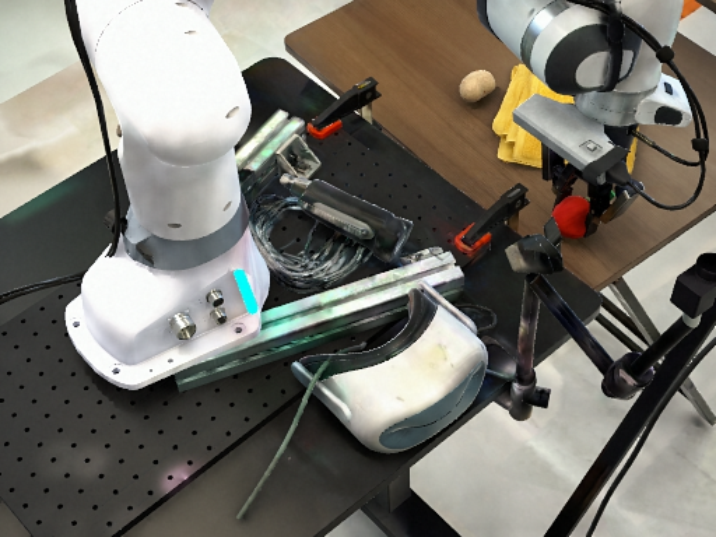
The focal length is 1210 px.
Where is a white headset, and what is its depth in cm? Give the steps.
Pixel: (453, 360)
Edges: (336, 416), (475, 327)
Span in pixels = √((475 − 336)² + (416 − 327)²) = 165 px
Physical span ≈ 17.6 cm
Depth = focal length × physical span ÷ span in pixels = 1210 × 17.6 ÷ 165 = 129.1 cm
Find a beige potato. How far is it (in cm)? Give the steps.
Pixel: (476, 84)
Edges: (460, 94), (492, 76)
Span in pixels = √((492 − 460)² + (94 − 76)²) = 37 px
Physical span ≈ 5.2 cm
Depth = focal length × physical span ÷ span in pixels = 1210 × 5.2 ÷ 37 = 170.1 cm
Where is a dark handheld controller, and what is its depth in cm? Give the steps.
Pixel: (340, 218)
Edges: (333, 229), (350, 195)
Span in pixels = √((350 − 333)² + (229 − 195)²) = 38 px
Physical span ≈ 4.3 cm
Depth = focal length × physical span ÷ span in pixels = 1210 × 4.3 ÷ 38 = 136.9 cm
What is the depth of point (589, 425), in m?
2.158
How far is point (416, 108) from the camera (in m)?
1.671
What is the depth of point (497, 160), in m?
1.600
